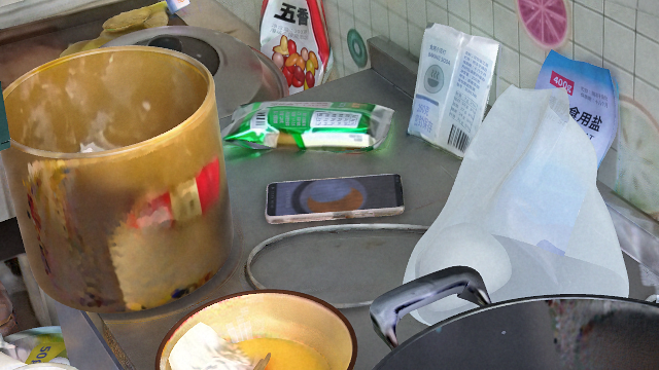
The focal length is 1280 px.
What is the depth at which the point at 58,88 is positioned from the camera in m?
1.46

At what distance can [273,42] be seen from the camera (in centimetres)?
204.2

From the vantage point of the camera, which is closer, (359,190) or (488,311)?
(488,311)

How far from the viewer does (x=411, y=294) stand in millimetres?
1019

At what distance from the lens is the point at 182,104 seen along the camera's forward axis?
147.3 centimetres

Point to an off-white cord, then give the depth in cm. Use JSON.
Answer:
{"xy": [383, 227], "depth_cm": 146.5}

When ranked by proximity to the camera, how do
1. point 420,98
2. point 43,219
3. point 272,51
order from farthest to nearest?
1. point 272,51
2. point 420,98
3. point 43,219

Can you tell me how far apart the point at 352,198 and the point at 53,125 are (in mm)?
358

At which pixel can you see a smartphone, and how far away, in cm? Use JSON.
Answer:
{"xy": [387, 187], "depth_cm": 152.3}

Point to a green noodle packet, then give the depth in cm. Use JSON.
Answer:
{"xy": [351, 117], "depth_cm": 162.6}

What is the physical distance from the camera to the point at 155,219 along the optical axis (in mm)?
1318

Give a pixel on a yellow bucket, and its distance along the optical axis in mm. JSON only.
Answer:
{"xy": [158, 158], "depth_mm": 1286}

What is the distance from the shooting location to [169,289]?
4.491 ft

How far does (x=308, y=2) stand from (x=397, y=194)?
54.7cm

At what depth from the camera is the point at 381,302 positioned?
1014 mm

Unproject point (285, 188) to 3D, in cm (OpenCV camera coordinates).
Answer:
(-5.3, 0.4, 153.9)

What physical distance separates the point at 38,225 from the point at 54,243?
0.080ft

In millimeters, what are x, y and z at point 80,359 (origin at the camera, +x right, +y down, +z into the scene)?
(-322, 226, 1650)

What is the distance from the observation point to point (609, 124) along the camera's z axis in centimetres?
137.9

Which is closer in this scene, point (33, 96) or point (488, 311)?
point (488, 311)

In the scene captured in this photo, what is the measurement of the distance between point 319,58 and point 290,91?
0.226ft
